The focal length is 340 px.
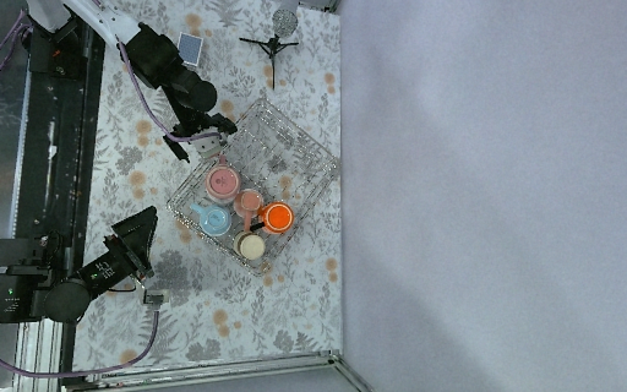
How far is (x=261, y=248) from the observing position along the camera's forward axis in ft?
2.898

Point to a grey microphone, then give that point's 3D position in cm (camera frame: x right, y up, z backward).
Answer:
(283, 21), at (-5.6, 32.6, -62.9)

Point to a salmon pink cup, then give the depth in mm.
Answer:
(249,207), 866 mm

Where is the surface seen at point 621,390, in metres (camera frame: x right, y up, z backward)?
(0.309, -0.195, -0.337)

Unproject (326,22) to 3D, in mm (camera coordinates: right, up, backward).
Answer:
(44, 594, -1152)

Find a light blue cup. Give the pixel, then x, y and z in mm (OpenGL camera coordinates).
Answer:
(221,219), at (-230, -59, -835)

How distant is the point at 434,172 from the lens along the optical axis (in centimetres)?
63.8

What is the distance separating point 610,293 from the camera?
35.0cm

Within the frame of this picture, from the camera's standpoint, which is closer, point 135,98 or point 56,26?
point 56,26

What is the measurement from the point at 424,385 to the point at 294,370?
1.607 ft

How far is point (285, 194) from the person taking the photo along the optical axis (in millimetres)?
1034

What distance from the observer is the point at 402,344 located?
0.723m

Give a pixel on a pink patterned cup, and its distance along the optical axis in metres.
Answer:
[221,190], 0.840 metres

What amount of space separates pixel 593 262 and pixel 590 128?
0.148 m

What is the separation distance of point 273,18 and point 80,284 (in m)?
0.562

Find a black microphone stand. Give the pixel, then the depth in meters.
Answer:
(272,42), 1.005 meters

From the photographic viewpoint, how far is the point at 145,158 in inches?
36.72

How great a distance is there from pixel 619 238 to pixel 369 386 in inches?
27.04

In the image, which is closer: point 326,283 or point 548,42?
point 548,42

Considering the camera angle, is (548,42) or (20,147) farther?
(20,147)

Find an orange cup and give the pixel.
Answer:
[281, 219]

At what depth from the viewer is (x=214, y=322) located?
929mm

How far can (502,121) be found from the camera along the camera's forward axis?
489mm
